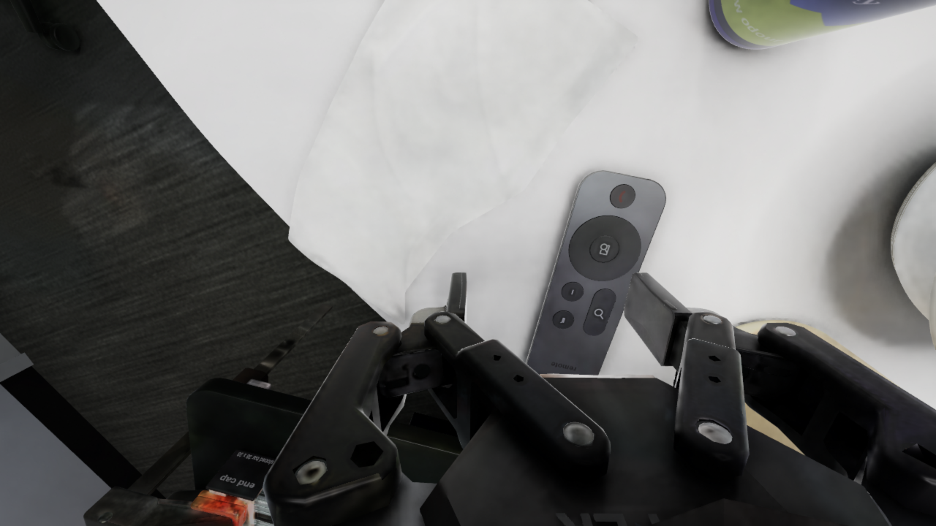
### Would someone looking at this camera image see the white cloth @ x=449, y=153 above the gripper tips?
Yes

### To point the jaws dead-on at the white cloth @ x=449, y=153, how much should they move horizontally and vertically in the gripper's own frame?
4.5 centimetres left, then 5.0 centimetres up

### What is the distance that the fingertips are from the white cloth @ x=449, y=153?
Approx. 9.3 centimetres

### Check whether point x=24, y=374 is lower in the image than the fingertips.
Yes

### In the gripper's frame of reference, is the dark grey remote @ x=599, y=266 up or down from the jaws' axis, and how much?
1.0 centimetres down

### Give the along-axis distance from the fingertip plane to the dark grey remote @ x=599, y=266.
Approx. 4.5 centimetres

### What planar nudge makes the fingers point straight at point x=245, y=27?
15.3 centimetres left, then 11.3 centimetres up

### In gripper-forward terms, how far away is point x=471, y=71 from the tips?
Approx. 6.2 centimetres

